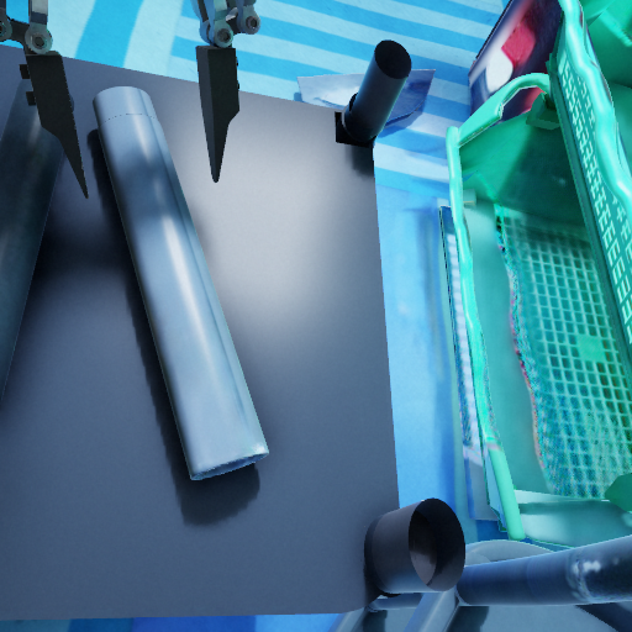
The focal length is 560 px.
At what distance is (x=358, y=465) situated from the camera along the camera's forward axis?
10.13 inches

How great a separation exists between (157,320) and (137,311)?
2.6 centimetres

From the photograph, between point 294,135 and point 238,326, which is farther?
point 294,135

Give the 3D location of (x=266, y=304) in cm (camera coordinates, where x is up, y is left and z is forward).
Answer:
(0.6, 2.5, 28.2)

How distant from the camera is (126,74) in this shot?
0.326 m

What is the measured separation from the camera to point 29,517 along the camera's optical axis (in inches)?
8.49

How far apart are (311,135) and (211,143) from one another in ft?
0.317

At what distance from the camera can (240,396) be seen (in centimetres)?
23.4

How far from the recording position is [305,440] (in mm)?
256

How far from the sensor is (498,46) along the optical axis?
0.883m

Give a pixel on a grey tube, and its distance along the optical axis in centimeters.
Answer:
(210,411), 22.6 centimeters

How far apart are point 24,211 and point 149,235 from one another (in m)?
0.053

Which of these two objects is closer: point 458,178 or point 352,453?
point 352,453

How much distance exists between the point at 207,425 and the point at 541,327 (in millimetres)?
645

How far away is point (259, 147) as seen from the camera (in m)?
0.327

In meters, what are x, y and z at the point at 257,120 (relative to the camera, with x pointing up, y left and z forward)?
(0.118, 0.035, 0.336)

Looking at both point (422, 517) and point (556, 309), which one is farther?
point (556, 309)

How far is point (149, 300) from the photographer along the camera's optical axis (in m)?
0.247
